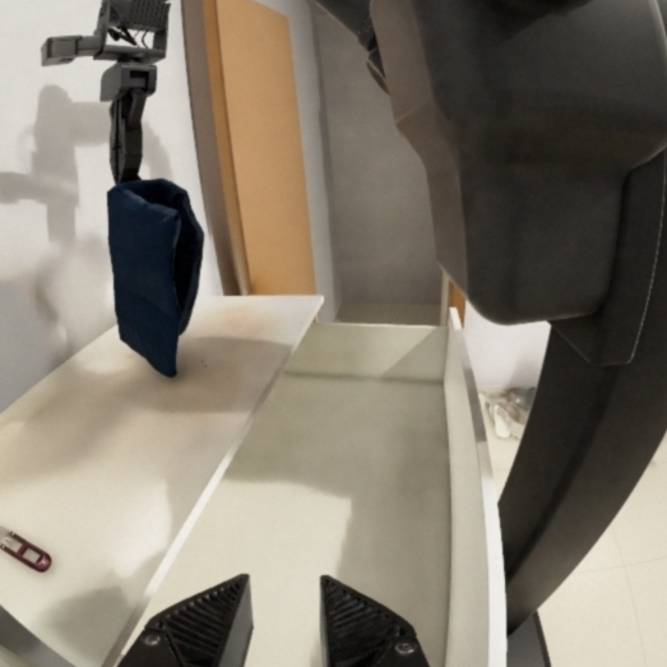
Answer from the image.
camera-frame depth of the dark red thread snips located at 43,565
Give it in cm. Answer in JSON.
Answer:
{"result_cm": 19.9}
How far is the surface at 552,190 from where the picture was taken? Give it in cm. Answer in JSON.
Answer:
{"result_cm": 22.0}
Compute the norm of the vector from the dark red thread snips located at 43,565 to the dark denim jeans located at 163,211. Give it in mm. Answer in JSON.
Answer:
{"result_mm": 388}
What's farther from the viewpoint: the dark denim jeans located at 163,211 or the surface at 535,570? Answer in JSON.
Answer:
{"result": "surface at 535,570"}
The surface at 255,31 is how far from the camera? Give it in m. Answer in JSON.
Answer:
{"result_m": 1.146}
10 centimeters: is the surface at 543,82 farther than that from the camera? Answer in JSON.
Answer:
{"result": true}
